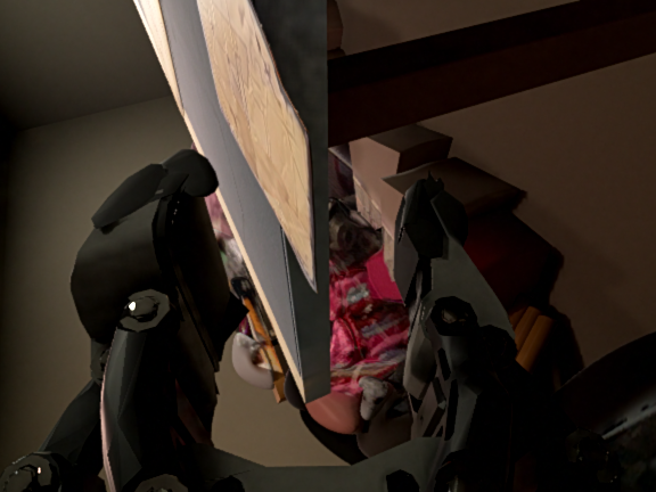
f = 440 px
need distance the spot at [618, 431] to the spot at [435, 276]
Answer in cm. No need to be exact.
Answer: 103 cm
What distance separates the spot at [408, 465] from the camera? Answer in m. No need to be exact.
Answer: 0.07 m
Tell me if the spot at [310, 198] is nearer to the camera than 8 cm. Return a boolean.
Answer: False
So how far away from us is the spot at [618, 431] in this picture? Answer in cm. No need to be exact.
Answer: 89 cm
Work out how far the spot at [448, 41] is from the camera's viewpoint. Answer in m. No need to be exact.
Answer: 0.45 m
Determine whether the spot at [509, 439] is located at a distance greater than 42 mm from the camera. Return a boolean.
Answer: True
